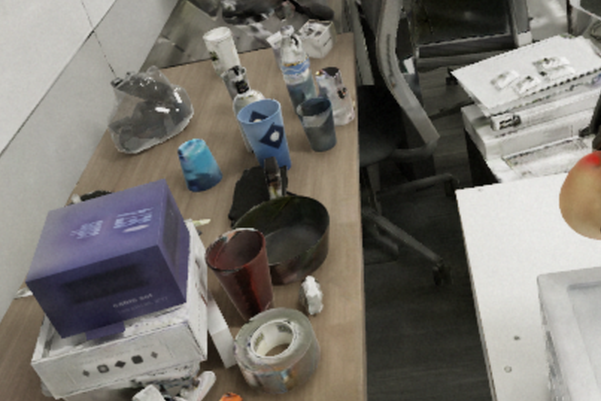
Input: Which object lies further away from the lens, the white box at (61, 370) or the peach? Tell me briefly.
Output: The white box is farther.
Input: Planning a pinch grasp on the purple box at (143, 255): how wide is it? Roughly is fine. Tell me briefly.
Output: Somewhere near 9 inches.
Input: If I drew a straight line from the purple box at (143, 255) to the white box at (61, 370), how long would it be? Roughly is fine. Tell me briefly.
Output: I'd say 8 inches.
